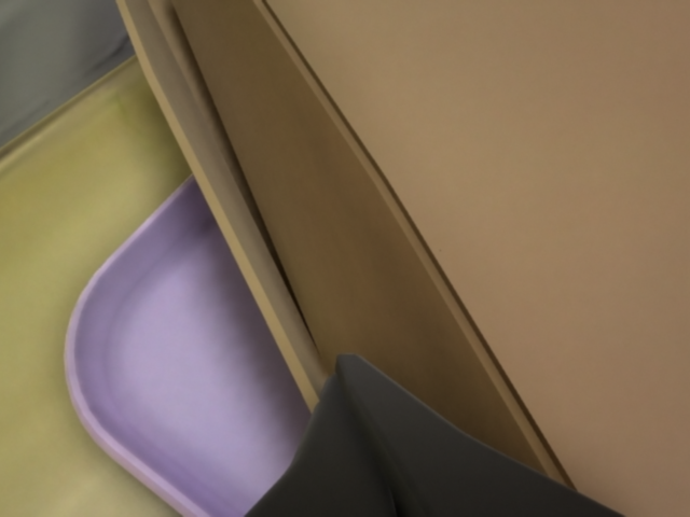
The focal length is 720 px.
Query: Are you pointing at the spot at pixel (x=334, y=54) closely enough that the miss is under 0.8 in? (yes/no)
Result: no
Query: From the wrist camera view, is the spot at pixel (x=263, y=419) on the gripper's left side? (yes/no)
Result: yes
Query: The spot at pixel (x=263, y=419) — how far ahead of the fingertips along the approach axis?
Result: 2.1 in
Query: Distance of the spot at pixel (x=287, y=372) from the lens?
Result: 6.6 in
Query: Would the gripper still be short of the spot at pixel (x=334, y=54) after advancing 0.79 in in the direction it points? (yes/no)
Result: yes
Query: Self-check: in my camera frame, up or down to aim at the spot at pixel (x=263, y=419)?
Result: down
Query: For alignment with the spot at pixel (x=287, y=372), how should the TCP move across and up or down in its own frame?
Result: 0.3 in left, 1.5 in down
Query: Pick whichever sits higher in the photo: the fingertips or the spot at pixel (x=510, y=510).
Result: the fingertips
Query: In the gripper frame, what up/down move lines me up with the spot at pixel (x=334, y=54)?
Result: 1.6 in up
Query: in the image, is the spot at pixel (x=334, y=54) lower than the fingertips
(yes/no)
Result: no
